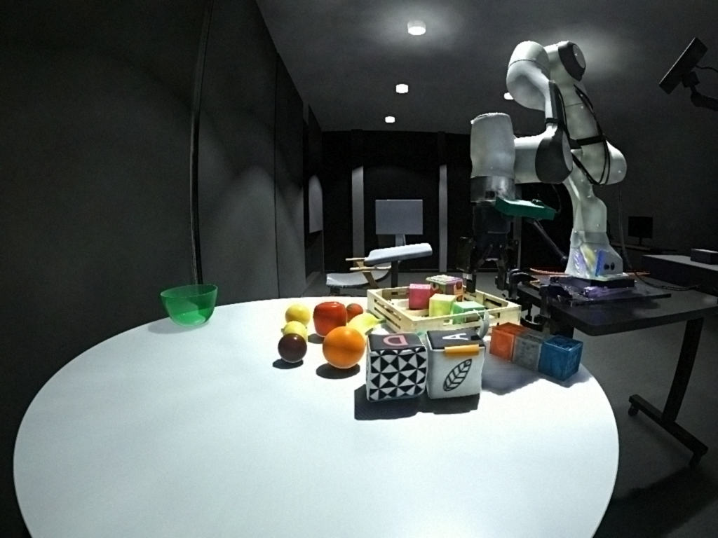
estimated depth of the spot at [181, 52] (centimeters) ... 106.4
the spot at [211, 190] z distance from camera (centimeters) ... 145.4
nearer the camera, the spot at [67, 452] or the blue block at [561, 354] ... spot at [67, 452]
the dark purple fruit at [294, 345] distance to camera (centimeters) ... 54.1
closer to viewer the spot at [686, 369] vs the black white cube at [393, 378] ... black white cube at [393, 378]
